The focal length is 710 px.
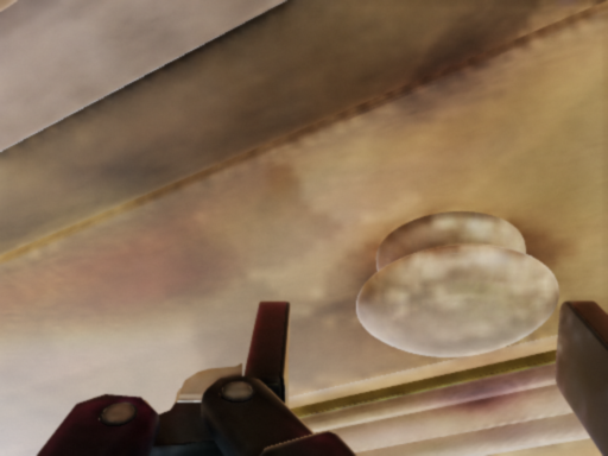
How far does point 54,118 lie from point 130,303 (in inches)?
2.61

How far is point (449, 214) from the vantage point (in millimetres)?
154

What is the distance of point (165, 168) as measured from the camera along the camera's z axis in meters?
0.15

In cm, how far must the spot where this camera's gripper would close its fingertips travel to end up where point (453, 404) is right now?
8.9

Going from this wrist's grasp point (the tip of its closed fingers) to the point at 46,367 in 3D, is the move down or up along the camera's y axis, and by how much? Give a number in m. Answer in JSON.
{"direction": "down", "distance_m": 0.020}

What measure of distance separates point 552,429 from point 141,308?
0.14m

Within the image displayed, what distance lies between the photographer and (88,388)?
9.25 inches

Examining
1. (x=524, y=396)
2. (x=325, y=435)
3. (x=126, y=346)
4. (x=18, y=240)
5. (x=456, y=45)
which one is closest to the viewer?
(x=325, y=435)

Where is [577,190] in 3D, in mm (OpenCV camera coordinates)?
(57, -8, 148)

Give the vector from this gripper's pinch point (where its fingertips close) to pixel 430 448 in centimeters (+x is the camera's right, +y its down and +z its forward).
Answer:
(1.7, 5.3, 7.9)

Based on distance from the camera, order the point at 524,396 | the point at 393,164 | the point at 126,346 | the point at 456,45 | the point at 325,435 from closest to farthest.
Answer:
the point at 325,435, the point at 456,45, the point at 393,164, the point at 126,346, the point at 524,396

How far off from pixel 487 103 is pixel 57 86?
7.9 cm

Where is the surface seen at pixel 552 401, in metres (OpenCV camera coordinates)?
(0.080, 0.056, 0.229)

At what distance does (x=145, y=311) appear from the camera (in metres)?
0.19

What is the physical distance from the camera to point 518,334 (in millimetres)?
158

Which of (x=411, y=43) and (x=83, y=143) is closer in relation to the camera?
(x=411, y=43)

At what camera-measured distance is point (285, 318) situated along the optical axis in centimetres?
14.8

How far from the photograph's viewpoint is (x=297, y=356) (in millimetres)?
213

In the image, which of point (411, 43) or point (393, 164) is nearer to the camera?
point (411, 43)

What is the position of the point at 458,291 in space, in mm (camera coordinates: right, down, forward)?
(32, 13, 145)

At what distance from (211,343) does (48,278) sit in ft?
0.17

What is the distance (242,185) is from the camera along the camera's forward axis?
0.15 metres

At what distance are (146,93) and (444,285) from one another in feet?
0.23

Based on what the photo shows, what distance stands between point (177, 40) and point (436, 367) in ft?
0.47

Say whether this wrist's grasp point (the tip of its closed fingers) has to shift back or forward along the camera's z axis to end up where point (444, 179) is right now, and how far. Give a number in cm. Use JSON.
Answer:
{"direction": "back", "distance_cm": 2.2}

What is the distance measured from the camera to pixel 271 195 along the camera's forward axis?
0.15 m

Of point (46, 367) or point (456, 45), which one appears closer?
point (456, 45)
